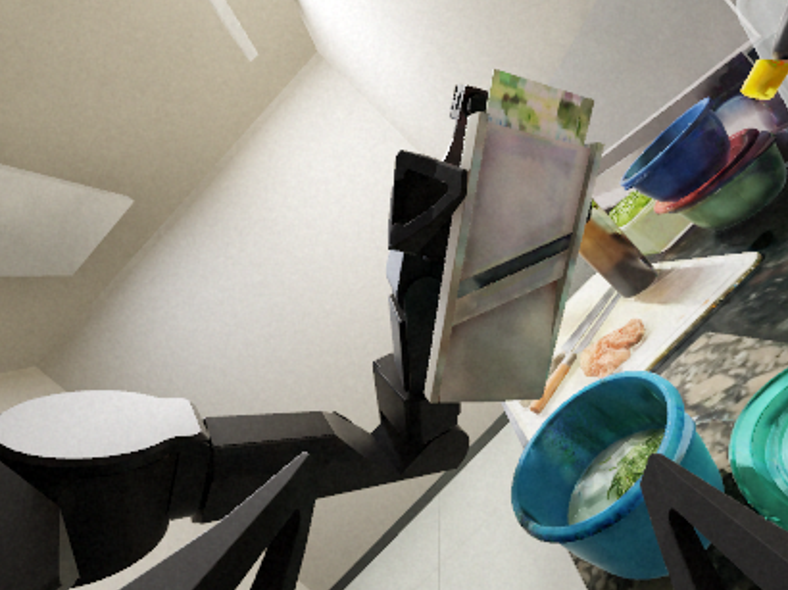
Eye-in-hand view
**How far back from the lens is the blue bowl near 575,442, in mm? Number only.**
407

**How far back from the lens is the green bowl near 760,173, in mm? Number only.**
597

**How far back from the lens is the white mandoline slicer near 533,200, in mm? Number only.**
234

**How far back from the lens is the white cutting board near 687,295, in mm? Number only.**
601

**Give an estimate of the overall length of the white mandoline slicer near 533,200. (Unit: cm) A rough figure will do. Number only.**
19

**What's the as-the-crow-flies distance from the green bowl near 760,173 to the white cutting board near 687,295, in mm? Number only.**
216

